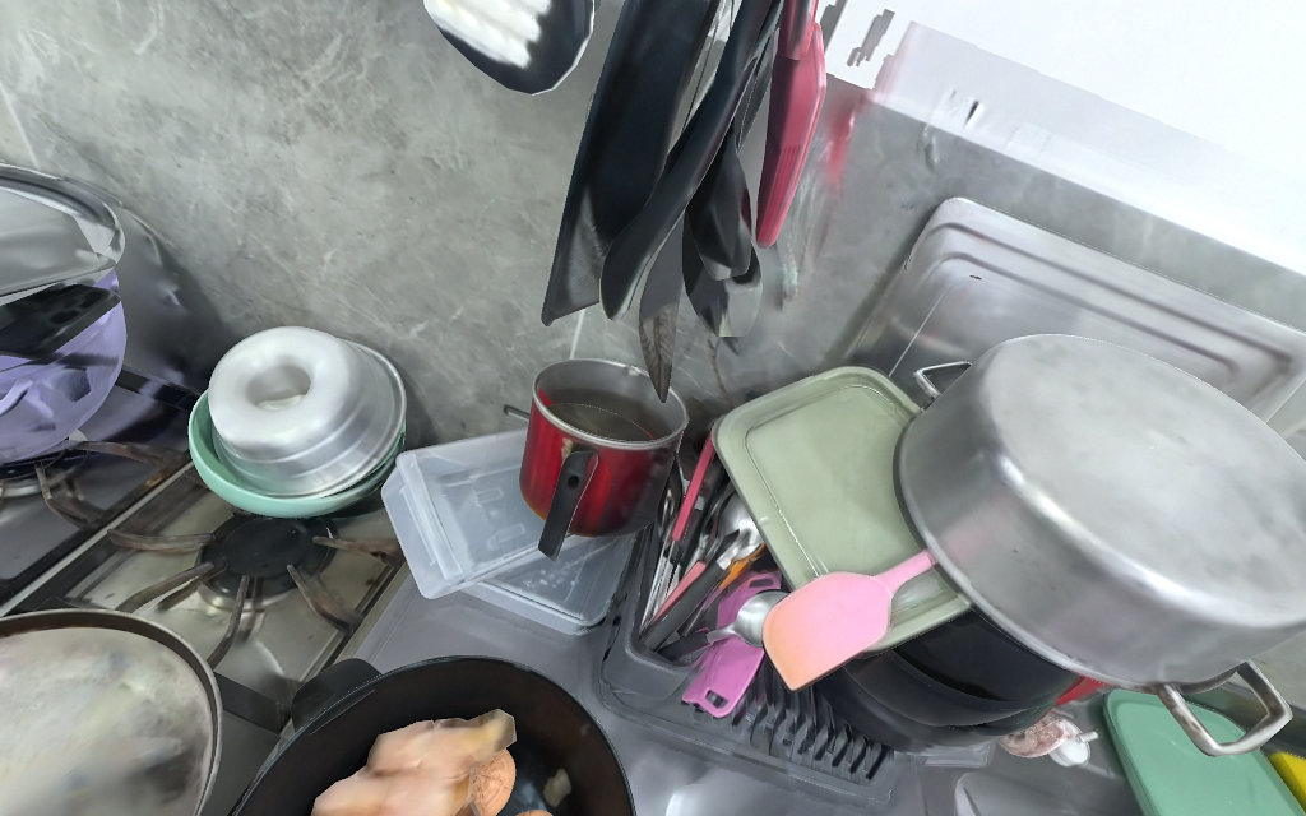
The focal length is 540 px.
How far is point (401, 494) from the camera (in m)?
0.423
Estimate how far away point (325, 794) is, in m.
0.322
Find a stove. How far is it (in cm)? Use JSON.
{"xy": [112, 546], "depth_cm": 50.5}
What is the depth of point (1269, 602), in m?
0.242
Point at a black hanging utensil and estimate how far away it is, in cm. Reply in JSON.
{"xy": [668, 59], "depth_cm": 16.4}
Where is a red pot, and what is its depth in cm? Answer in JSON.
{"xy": [617, 481], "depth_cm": 42.4}
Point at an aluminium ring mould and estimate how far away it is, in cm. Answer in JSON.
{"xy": [306, 389], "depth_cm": 53.1}
